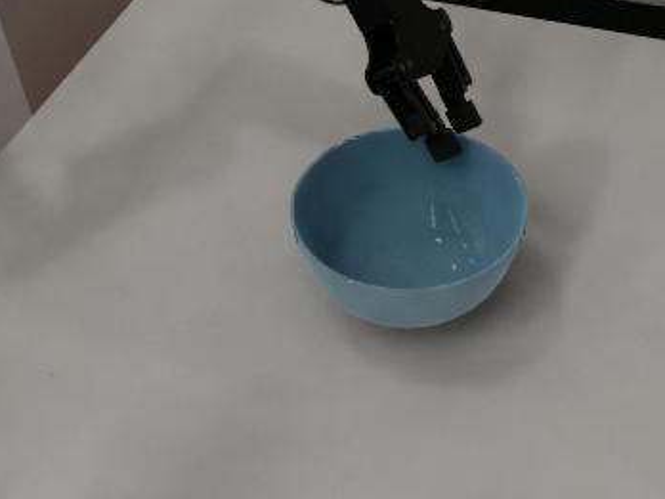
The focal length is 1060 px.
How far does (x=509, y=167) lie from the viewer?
0.69 meters

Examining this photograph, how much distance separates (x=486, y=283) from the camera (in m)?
0.64

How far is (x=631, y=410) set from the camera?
646 mm

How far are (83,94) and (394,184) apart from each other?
30.7cm

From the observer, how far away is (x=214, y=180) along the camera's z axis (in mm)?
814

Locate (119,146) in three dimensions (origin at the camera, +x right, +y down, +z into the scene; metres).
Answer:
(-0.170, -0.082, 0.849)

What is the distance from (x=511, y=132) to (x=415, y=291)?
0.835 feet

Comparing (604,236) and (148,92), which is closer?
(604,236)

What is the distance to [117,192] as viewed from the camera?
0.81 meters

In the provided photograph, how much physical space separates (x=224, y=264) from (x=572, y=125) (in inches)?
11.59

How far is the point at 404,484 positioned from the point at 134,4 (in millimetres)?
564

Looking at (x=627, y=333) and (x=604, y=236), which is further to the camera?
(x=604, y=236)

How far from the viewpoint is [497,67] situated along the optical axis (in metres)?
0.89

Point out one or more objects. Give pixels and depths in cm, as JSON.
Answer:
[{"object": "blue bowl", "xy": [440, 255], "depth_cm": 73.7}]

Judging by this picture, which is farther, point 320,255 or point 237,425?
point 320,255

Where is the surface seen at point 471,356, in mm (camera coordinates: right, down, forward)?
(89, 69, 681)

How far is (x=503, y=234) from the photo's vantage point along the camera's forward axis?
2.315 feet

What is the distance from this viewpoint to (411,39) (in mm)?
682
